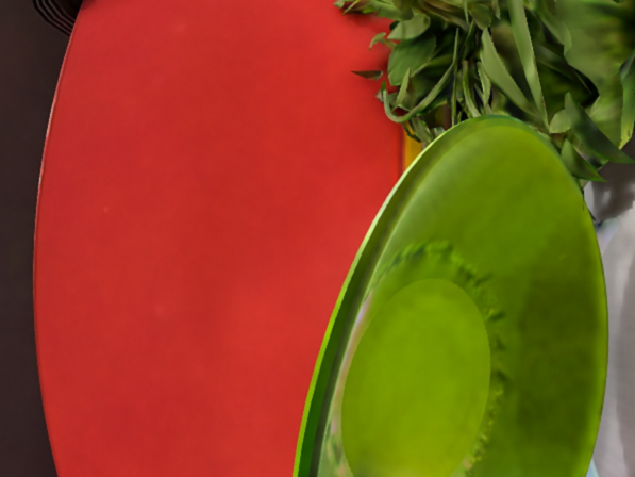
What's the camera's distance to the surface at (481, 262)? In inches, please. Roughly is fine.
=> Roughly 6 inches.
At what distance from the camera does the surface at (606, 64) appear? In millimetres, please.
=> I'd estimate 120 millimetres.
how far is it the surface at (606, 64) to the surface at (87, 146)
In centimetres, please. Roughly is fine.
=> I get 35 centimetres.
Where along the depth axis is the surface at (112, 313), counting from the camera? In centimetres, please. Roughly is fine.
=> The surface at (112, 313) sits about 26 centimetres away.
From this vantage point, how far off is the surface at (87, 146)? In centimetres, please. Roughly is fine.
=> It's 27 centimetres away.
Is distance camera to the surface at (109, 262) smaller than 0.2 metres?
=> no
